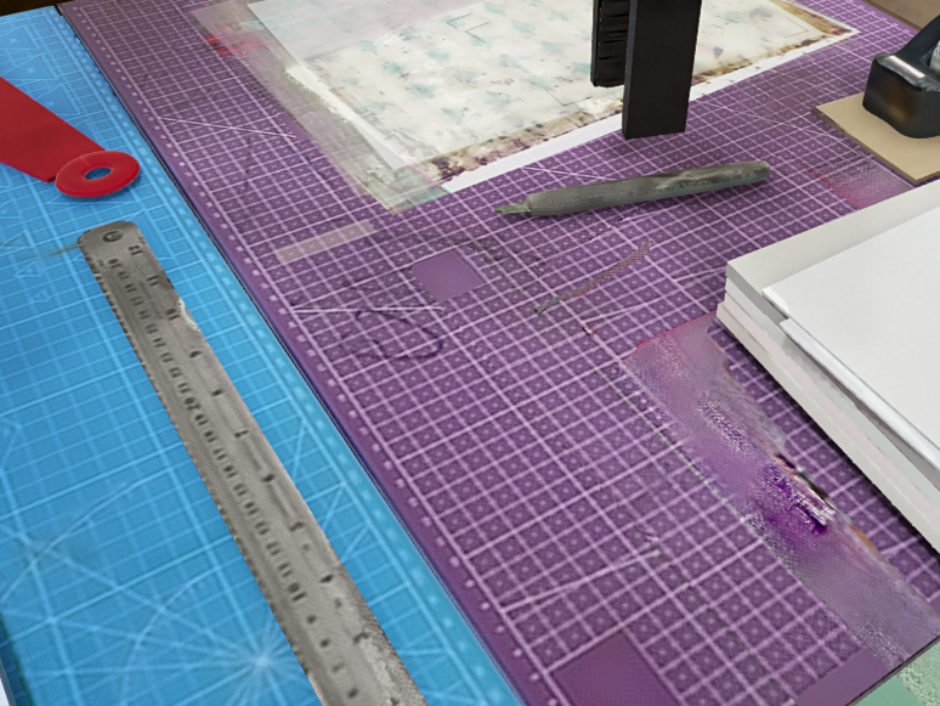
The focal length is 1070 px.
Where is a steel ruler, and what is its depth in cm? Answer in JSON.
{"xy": [298, 587], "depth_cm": 35.0}
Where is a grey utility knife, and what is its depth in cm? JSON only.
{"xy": [705, 180], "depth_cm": 53.1}
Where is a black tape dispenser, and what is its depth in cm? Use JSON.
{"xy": [902, 86], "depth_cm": 57.1}
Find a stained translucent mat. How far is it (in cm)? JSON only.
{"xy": [452, 82], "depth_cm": 60.6}
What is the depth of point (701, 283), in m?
0.482
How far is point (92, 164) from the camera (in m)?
0.526
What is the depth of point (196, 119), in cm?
57.1
